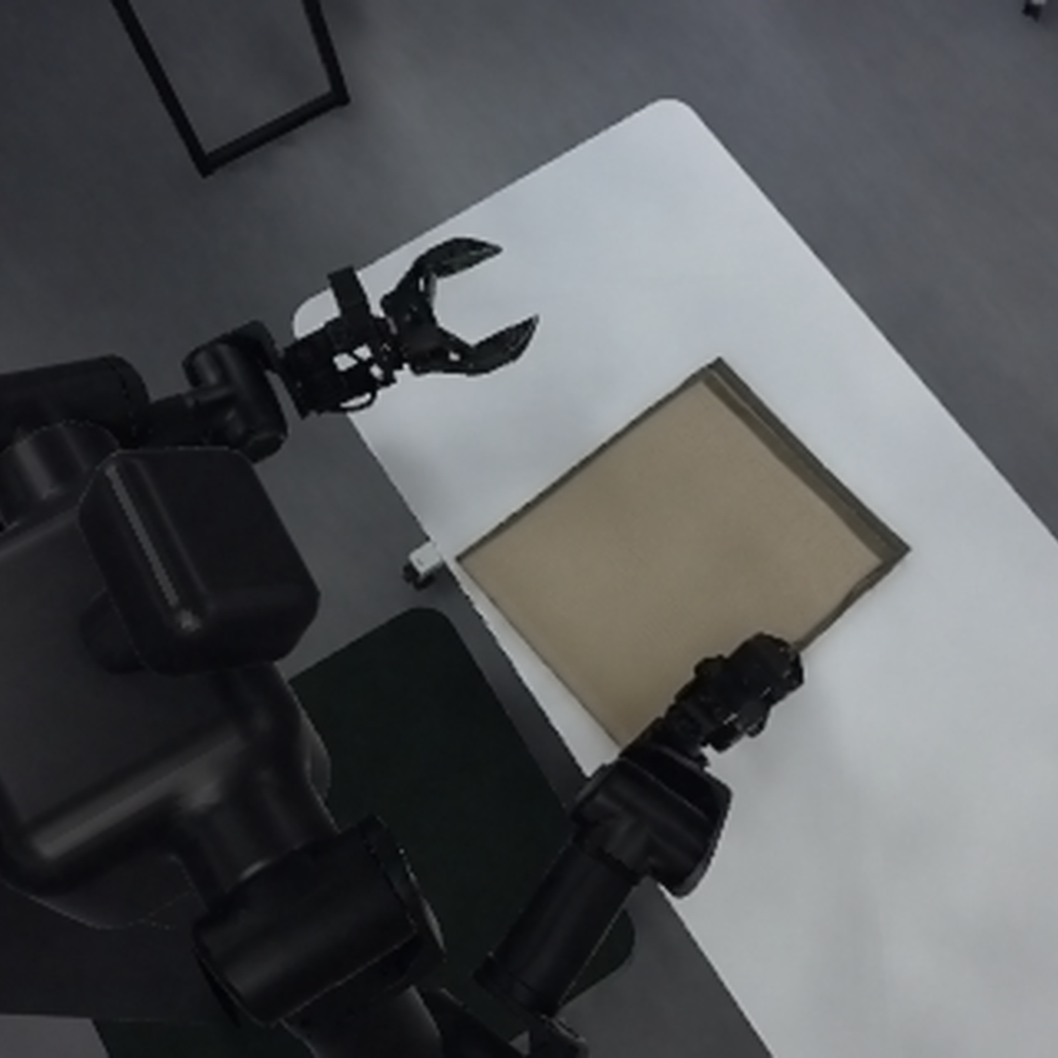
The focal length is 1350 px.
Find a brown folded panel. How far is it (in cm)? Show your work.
Pixel: (695, 514)
Opposite edges: (552, 670), (808, 449)
Size in pixels = √((808 - 552)² + (670 - 449)²) = 338 px
Physical size ≈ 39.6 cm
Distance = focal length · physical size / size in pixels = 1350 · 39.6 / 338 = 158.2 cm
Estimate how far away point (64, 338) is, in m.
2.58
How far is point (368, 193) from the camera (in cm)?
268.7
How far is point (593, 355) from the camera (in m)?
1.65
